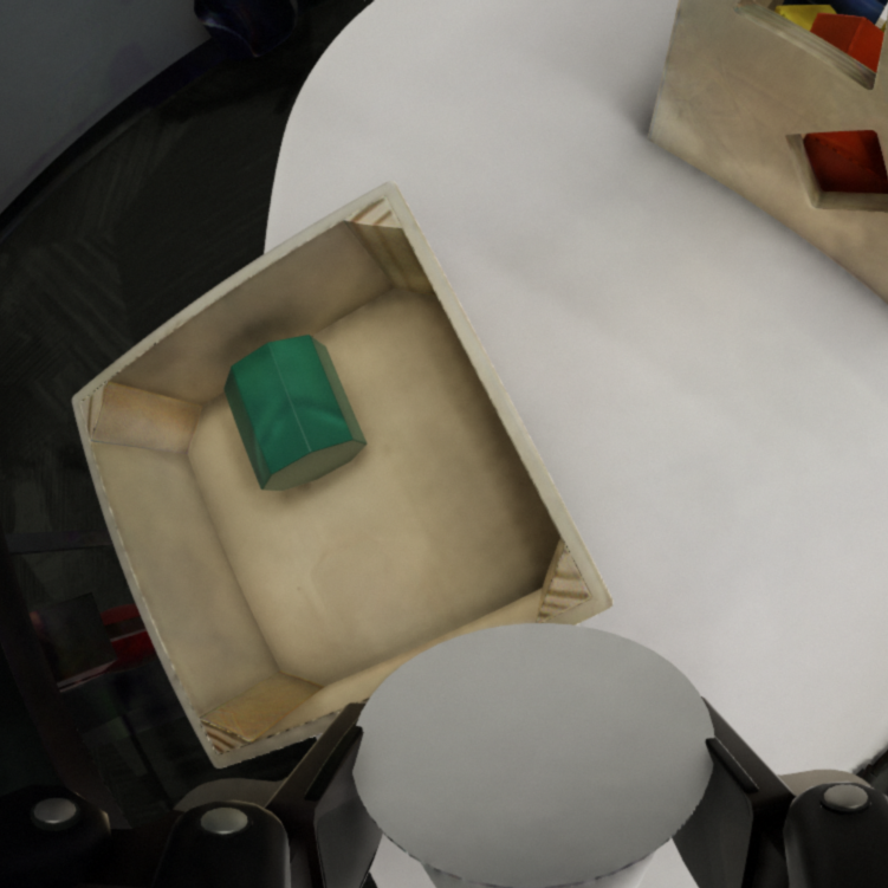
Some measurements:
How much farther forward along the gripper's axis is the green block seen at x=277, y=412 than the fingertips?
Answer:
76 millimetres
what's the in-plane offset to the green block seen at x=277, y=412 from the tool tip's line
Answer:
left: 74 millimetres, up: 68 millimetres
